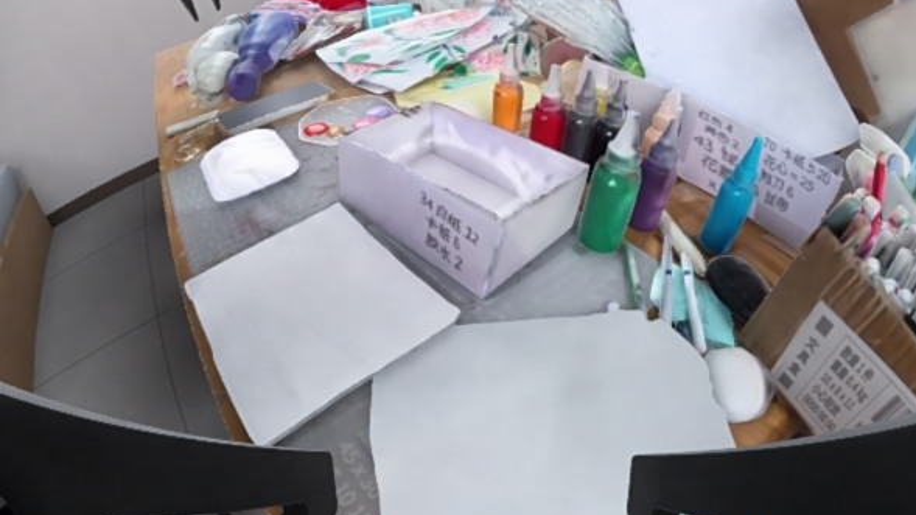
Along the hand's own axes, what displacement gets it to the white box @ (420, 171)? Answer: 67 mm left, 150 mm up, 288 mm forward
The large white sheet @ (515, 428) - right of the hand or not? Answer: yes
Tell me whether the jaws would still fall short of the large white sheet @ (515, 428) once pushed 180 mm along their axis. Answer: no
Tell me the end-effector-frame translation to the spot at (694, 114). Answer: 204 mm right, 218 mm up, 285 mm forward
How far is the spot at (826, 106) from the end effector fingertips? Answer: 449 mm
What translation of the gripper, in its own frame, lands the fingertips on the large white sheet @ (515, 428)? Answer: 13 mm right, 31 mm down, 134 mm forward
